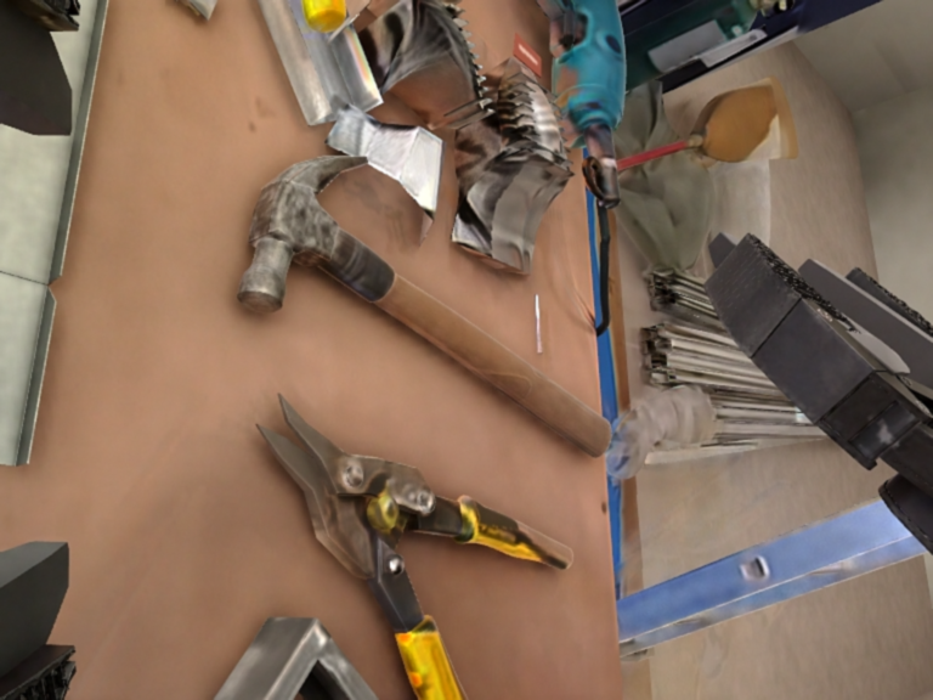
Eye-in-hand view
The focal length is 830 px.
Operator: In this picture, how far from the camera is pixel (67, 348)? Report lengths in cm. Format: JSON
Robot: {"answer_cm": 33.0}
Operator: Does the extended centerline of the gripper come within 5 centimetres of the yellow handled tin snips at (366, 511)? Format: JSON
Robot: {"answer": false}
Operator: Quick one: lateral offset from the jaws to pixel (380, 311)? Report lengths in cm. Format: JSON Count left as positive.
Robot: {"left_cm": -2.4}
Operator: With depth held fixed, what translation aligns the gripper with pixel (804, 376)? Report lengths in cm. Format: JSON Use signs: + is left and up.
Robot: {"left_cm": -19.0, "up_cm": -1.2}
